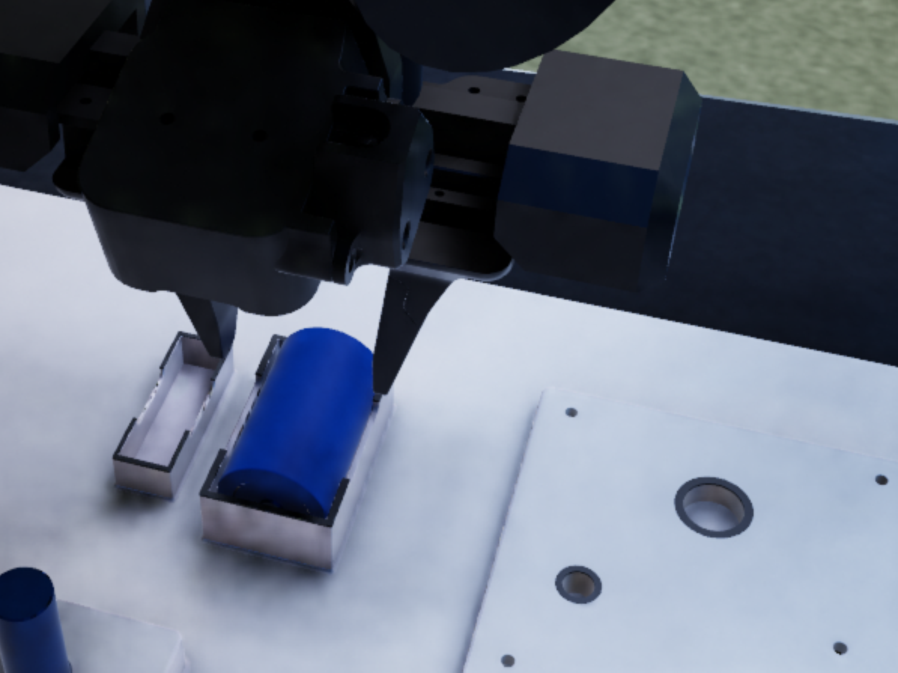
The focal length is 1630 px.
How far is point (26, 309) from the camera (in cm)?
53.8
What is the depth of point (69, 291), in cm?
54.4
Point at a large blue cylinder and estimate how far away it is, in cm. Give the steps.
Position in the image: (312, 404)
Endpoints: (255, 401), (356, 447)
Apparent size = sqrt((356 - 255)**2 + (447 - 401)**2) = 111 px
Physical size ~ 3.2 cm
Depth = focal length * physical size / apparent size = 1630 * 3.2 / 111 = 47.0 cm
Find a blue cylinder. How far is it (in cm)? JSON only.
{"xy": [23, 637], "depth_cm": 39.3}
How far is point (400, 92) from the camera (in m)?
0.364
